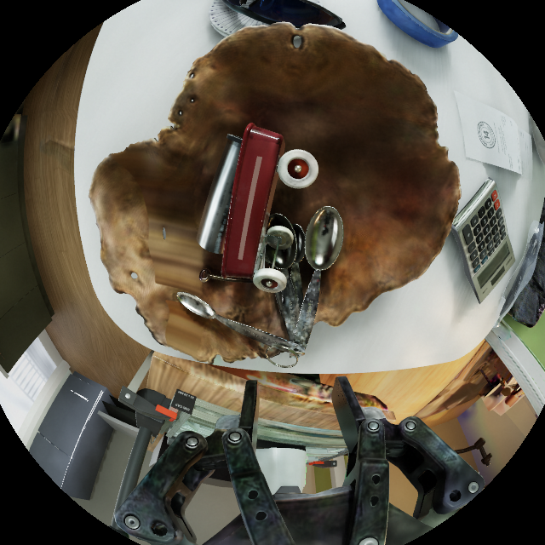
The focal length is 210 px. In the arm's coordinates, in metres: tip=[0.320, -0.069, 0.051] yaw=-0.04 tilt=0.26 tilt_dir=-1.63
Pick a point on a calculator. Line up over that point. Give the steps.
Calculator: pixel (490, 239)
Where the gripper would land: (290, 321)
Error right in the picture: about 0.269 m
Error up in the picture: about 0.081 m
Picture right, in the arm's axes = (cos(yaw), sin(yaw)) = (cos(-0.04), sin(-0.04)) = (0.999, -0.040)
Picture up, in the arm's axes = (-sin(yaw), cos(yaw)) = (0.040, 0.999)
Move = error right * picture right + error up * picture up = 0.269 * (0.999, -0.040) + 0.081 * (0.040, 0.999) = (0.272, 0.070) m
New position = tip + move = (0.320, -0.069) + (0.272, 0.070) = (0.592, 0.001) m
Length of the move = sqrt(0.272^2 + 0.070^2) = 0.281 m
Already lined up (within 0.02 m)? 0.281 >= 0.02, so no
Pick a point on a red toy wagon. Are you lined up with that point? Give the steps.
Red toy wagon: pixel (248, 194)
Where the gripper would land: (290, 321)
Error right in the picture: about -0.029 m
Error up in the picture: about 0.106 m
Picture right, in the arm's axes = (cos(yaw), sin(yaw)) = (cos(-0.04), sin(-0.04)) = (0.999, -0.040)
Picture up, in the arm's axes = (-sin(yaw), cos(yaw)) = (0.040, 0.999)
Move = error right * picture right + error up * picture up = -0.029 * (0.999, -0.040) + 0.106 * (0.040, 0.999) = (-0.025, 0.107) m
New position = tip + move = (0.320, -0.069) + (-0.025, 0.107) = (0.295, 0.038) m
Length of the move = sqrt((-0.025)^2 + 0.107^2) = 0.110 m
Lined up (within 0.02 m)? 0.110 >= 0.02, so no
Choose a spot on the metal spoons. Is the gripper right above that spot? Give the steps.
Metal spoons: pixel (323, 244)
Where the gripper would land: (290, 321)
Error right in the picture: about 0.027 m
Error up in the picture: about 0.060 m
Picture right, in the arm's axes = (cos(yaw), sin(yaw)) = (cos(-0.04), sin(-0.04)) = (0.999, -0.040)
Picture up, in the arm's axes = (-sin(yaw), cos(yaw)) = (0.040, 0.999)
Move = error right * picture right + error up * picture up = 0.027 * (0.999, -0.040) + 0.060 * (0.040, 0.999) = (0.029, 0.059) m
New position = tip + move = (0.320, -0.069) + (0.029, 0.059) = (0.349, -0.010) m
Length of the move = sqrt(0.029^2 + 0.059^2) = 0.066 m
Lined up (within 0.02 m)? 0.066 >= 0.02, so no
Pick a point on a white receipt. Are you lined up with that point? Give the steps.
White receipt: pixel (473, 149)
Where the gripper would land: (290, 321)
Error right in the picture: about 0.214 m
Error up in the picture: about 0.184 m
Picture right, in the arm's axes = (cos(yaw), sin(yaw)) = (cos(-0.04), sin(-0.04)) = (0.999, -0.040)
Picture up, in the arm's axes = (-sin(yaw), cos(yaw)) = (0.040, 0.999)
Move = error right * picture right + error up * picture up = 0.214 * (0.999, -0.040) + 0.184 * (0.040, 0.999) = (0.221, 0.175) m
New position = tip + move = (0.320, -0.069) + (0.221, 0.175) = (0.541, 0.106) m
Length of the move = sqrt(0.221^2 + 0.175^2) = 0.282 m
Lined up (within 0.02 m)? 0.282 >= 0.02, so no
